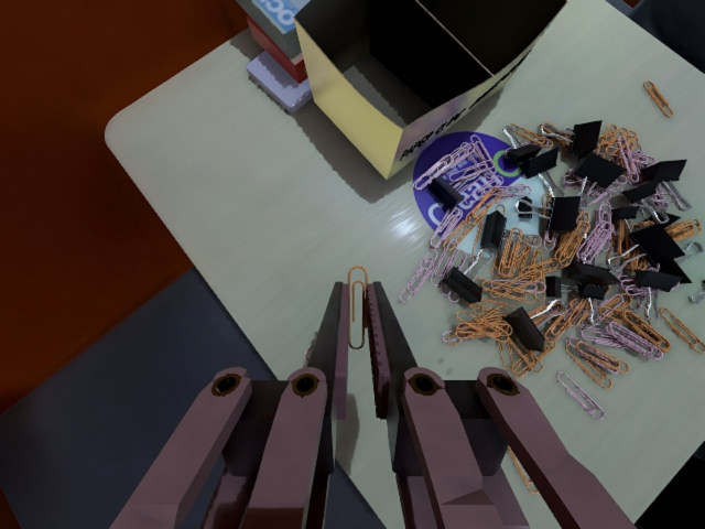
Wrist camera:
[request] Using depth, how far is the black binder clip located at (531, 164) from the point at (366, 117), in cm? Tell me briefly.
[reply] Best guess: 16.8 cm.
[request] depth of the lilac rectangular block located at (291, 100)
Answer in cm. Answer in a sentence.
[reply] The lilac rectangular block located at (291, 100) sits about 22.9 cm away.
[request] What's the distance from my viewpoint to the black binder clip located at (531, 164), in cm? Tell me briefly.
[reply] Close to 21.2 cm.
